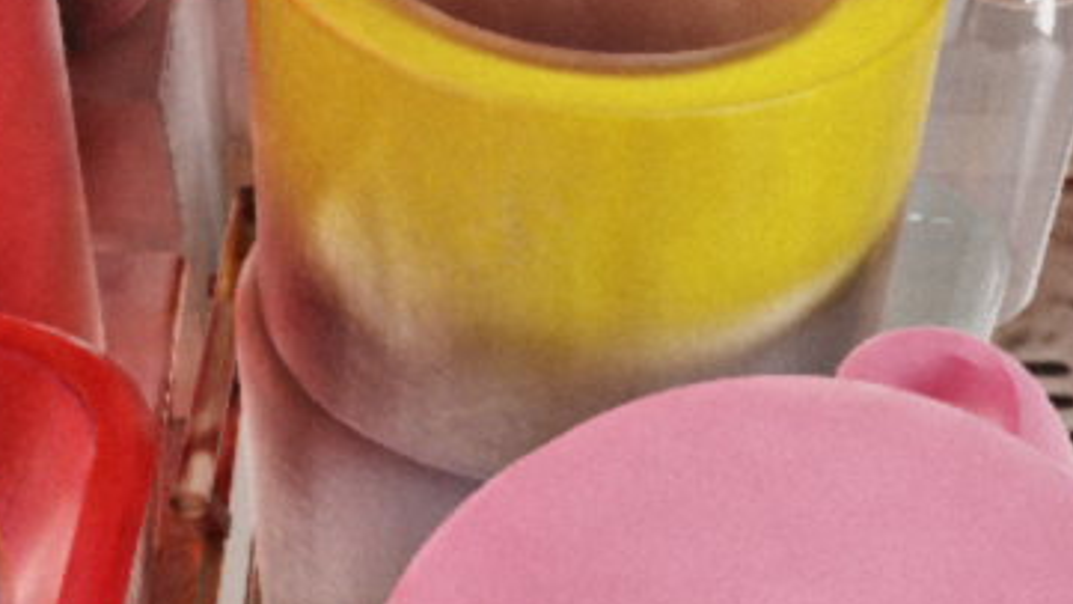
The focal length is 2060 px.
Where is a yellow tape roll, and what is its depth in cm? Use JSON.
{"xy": [560, 191], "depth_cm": 27.3}
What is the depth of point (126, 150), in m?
0.451
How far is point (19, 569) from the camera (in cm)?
34.9
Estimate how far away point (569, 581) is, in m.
0.162
